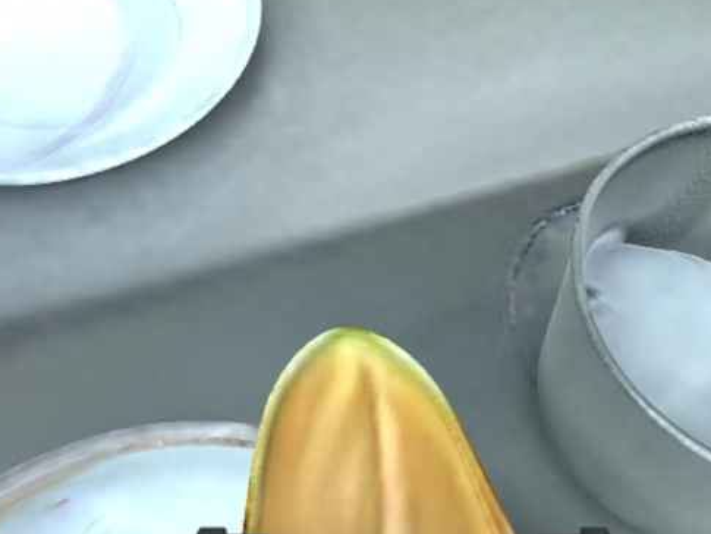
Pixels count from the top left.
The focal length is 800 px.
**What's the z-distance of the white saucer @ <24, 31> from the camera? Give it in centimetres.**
41 centimetres

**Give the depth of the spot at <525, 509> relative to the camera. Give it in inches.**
11 inches

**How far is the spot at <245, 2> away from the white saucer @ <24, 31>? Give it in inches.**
4 inches

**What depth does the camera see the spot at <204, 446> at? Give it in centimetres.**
22 centimetres

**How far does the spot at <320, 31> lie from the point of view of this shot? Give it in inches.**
16 inches

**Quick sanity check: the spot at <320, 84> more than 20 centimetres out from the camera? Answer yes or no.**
Yes

